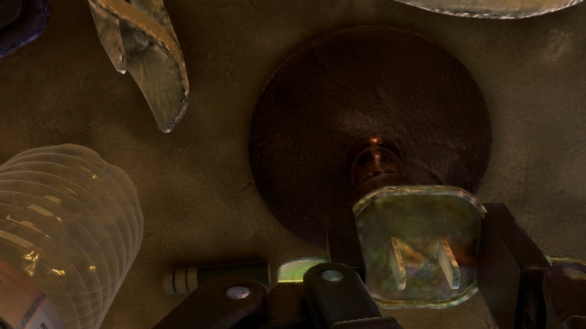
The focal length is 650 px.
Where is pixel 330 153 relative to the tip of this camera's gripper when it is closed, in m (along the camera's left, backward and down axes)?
(0.018, -0.066, -0.023)

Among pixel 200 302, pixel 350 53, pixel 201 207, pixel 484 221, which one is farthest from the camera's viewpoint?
pixel 201 207

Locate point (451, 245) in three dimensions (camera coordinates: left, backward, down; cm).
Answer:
(-4.1, -16.7, 2.1)

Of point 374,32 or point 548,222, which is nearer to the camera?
point 374,32

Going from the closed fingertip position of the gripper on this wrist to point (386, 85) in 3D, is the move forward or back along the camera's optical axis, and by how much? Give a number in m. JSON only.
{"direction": "forward", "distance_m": 0.061}

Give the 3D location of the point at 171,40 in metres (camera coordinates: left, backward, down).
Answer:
(0.040, -0.215, -0.041)

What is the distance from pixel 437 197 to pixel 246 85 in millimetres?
108

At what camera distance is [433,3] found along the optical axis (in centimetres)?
22.2

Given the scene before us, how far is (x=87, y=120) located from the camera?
253 millimetres

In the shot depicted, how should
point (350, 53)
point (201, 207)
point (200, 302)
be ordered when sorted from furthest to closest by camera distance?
point (201, 207) → point (350, 53) → point (200, 302)

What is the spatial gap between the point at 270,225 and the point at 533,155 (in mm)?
109

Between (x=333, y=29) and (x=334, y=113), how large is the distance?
0.032 meters

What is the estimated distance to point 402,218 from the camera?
0.165 meters

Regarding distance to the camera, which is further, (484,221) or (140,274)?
(140,274)

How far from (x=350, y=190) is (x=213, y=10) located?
84 mm

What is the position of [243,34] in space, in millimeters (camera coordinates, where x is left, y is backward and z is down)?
(19, -241, -49)

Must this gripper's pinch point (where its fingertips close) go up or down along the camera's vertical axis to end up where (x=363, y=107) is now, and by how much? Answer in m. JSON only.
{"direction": "up", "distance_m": 0.040}

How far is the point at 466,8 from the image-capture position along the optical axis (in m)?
0.222

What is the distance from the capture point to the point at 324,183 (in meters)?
0.244

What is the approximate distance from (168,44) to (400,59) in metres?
0.083

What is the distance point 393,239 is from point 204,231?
4.75 inches

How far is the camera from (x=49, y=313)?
0.167m

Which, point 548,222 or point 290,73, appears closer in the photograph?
point 290,73

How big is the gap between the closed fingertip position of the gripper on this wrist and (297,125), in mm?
81

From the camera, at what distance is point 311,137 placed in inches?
9.43

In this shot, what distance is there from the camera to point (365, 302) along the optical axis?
11.7cm

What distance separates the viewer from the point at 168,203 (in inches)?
10.40
